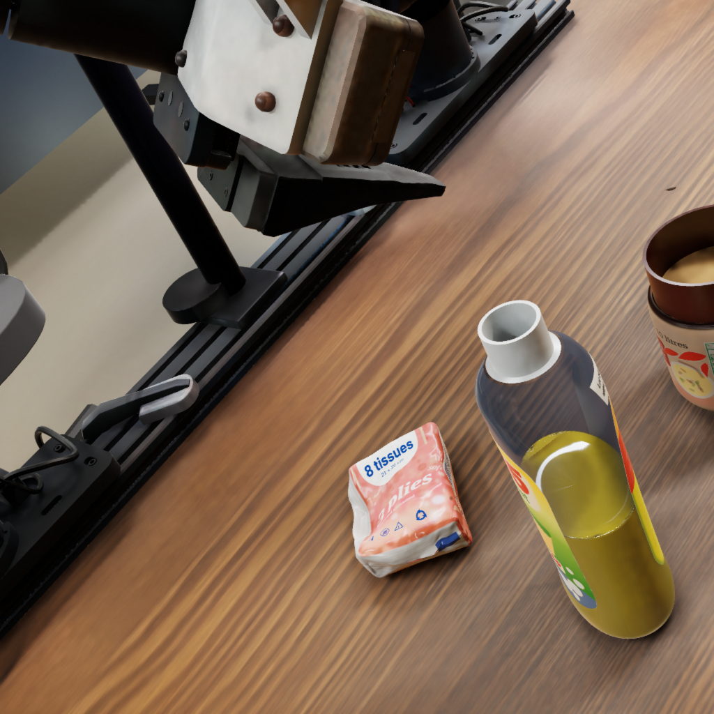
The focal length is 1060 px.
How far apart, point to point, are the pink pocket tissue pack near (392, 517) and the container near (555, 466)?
15.7 cm
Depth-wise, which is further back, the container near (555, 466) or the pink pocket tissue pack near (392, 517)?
The pink pocket tissue pack
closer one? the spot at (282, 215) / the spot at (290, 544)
The spot at (282, 215)
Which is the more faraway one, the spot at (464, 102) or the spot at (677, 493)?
The spot at (464, 102)
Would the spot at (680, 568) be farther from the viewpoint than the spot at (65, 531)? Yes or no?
No
